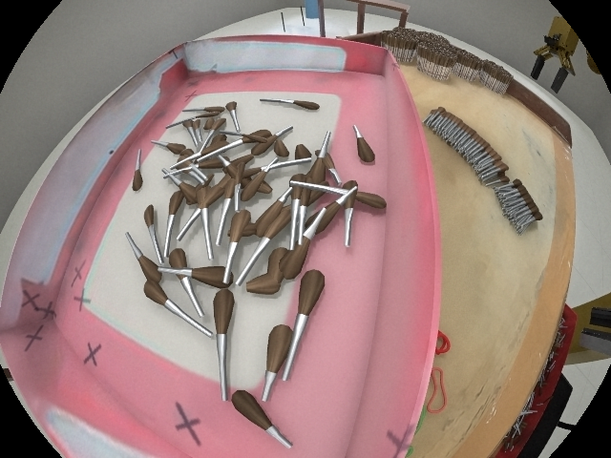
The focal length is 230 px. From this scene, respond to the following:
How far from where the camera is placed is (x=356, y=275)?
0.098 m

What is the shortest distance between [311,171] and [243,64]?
0.609 ft

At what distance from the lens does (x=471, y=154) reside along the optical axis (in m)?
0.192

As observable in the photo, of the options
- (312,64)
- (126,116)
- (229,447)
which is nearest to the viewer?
(229,447)

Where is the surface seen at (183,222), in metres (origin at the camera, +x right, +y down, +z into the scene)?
(-0.068, -0.003, 0.116)

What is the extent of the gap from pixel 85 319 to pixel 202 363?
9.2cm

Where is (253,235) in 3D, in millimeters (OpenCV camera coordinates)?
(-25, 3, 110)

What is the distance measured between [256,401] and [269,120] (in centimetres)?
16.8

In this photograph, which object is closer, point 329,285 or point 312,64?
point 329,285

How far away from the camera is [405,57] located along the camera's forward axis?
314 millimetres

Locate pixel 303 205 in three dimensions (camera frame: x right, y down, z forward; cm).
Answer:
(-0.1, -1.1, 10.9)

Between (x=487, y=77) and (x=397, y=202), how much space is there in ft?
1.522

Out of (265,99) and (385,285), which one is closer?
(385,285)

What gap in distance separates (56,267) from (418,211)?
0.227 m

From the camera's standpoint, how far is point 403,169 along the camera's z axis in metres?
0.105

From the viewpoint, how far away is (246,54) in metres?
0.192

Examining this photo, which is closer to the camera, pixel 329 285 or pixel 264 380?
pixel 264 380

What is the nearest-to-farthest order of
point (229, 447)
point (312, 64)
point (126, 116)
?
point (229, 447) < point (126, 116) < point (312, 64)

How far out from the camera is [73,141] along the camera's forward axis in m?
0.095

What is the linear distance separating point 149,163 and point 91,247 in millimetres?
77

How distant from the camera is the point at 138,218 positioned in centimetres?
11.9

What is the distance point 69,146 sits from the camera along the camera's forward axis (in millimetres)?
93

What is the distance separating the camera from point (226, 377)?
79 mm
